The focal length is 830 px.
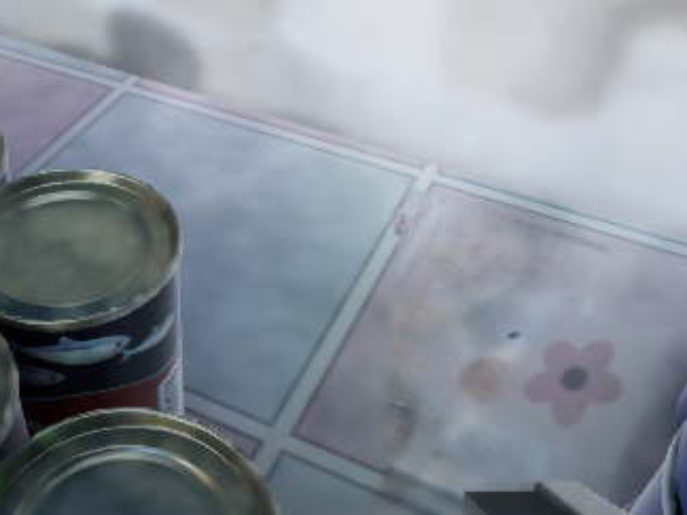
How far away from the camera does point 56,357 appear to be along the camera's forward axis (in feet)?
0.57

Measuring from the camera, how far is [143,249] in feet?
0.62

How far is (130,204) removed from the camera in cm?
20.0

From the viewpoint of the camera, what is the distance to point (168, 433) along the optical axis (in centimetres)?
15.3

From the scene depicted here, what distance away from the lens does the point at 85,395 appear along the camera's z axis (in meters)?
0.18

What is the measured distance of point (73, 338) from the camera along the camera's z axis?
0.17m

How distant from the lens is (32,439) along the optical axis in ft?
0.47

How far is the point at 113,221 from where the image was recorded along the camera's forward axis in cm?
19.6

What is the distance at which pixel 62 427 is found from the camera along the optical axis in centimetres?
14.7
